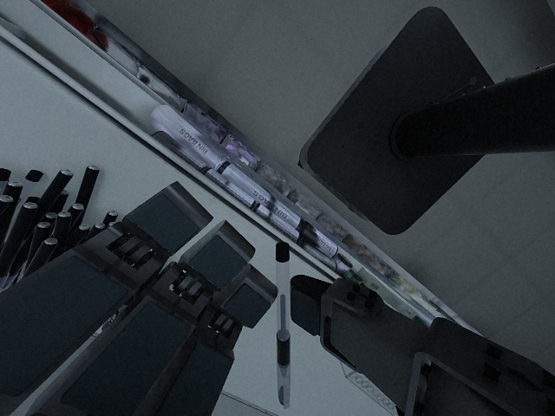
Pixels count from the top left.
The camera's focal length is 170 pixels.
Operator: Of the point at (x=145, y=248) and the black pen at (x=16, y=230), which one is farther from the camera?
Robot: The more distant is the black pen at (x=16, y=230).
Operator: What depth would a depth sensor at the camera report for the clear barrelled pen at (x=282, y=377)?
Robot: I'd say 12.9 cm.
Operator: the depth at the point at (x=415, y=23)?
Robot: The point at (x=415, y=23) sits about 53.0 cm away.
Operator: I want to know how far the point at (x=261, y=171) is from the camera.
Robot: Around 79.1 cm.
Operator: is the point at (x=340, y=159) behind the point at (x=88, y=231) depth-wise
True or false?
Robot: True.
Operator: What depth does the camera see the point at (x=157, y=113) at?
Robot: That's 34.4 cm.
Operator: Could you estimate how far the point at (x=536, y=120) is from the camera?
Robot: It's 28.9 cm away.
